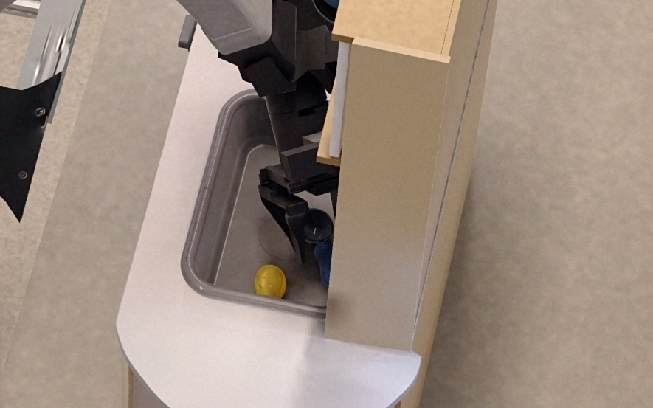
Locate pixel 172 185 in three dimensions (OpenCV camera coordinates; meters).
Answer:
(-0.148, -0.018, 3.495)

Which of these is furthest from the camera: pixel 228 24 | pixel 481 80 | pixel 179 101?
pixel 481 80

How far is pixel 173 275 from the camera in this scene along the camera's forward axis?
135.55 inches

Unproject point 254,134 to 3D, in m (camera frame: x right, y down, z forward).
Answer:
(-0.070, -0.068, 3.589)

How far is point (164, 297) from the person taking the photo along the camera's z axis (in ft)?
11.253

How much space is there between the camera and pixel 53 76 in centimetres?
358.1

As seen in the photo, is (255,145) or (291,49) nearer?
(291,49)

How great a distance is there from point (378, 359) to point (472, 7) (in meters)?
0.350

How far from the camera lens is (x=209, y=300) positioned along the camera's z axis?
3431 mm

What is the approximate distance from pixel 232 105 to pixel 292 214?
188 mm

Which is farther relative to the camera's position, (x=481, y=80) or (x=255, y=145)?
(x=481, y=80)

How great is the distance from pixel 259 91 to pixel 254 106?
0.183 metres

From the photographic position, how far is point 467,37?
10.873 ft

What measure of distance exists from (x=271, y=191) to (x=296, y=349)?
153mm

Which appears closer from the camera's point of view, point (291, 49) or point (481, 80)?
point (291, 49)

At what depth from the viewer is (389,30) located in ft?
9.866

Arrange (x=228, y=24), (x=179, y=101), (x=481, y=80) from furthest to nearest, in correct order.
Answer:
(x=481, y=80)
(x=179, y=101)
(x=228, y=24)

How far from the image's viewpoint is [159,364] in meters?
3.392

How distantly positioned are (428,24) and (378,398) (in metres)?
0.497

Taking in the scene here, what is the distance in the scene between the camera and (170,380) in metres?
3.384

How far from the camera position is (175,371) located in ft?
11.120

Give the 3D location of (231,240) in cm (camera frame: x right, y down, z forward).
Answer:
(-9.2, 3.5, 353.4)

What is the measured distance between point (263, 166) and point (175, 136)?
104 mm
